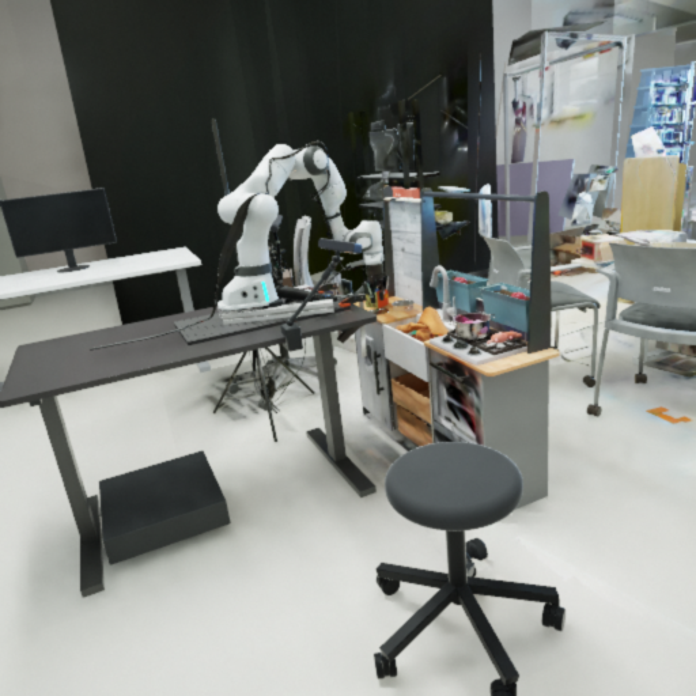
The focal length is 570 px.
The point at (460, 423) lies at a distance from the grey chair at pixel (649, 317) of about 1.04m.
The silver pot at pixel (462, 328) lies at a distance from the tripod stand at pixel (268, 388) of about 1.32m.
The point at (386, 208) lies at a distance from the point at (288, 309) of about 0.87m.
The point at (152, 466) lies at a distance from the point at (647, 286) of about 2.16m.
